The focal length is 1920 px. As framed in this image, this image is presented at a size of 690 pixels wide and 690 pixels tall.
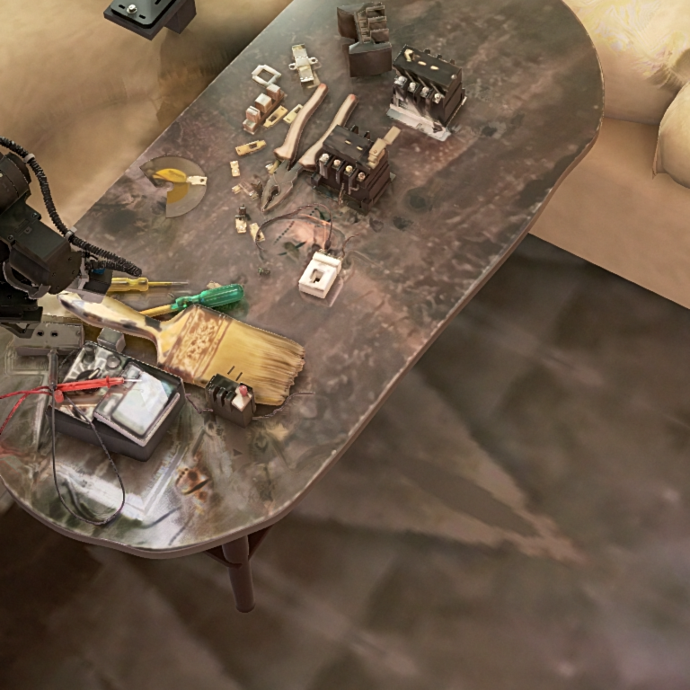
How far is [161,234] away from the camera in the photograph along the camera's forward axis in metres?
2.474

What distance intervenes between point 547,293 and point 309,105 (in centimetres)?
64.1

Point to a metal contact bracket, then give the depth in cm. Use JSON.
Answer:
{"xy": [305, 72], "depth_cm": 259.2}

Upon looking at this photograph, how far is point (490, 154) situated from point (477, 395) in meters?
0.523

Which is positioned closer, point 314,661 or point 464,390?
point 314,661

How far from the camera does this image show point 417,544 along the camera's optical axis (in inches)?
110.51

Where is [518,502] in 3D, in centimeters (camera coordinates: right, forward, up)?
(25.7, 283.8, -23.3)

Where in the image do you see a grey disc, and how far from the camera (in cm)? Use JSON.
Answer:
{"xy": [181, 191], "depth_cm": 250.4}

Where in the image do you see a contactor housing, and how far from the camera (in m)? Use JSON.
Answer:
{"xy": [375, 57], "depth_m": 2.557}

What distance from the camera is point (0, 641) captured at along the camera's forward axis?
2745mm

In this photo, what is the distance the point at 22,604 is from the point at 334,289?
72.6cm

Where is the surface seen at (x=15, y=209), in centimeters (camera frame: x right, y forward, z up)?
(-36.6, 213.4, 15.0)

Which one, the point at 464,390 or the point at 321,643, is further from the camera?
the point at 464,390

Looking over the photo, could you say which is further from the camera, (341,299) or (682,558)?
(682,558)

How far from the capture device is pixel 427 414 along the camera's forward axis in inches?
114.91

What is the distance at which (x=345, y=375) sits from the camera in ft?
7.732

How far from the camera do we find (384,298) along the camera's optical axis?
95.03 inches

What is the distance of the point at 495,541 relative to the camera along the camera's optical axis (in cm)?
280.6

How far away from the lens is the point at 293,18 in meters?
2.656

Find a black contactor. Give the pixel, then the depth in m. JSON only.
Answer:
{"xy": [424, 84], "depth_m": 2.500}

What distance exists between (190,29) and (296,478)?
0.819m

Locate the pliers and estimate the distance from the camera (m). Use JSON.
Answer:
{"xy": [283, 176], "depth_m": 2.500}
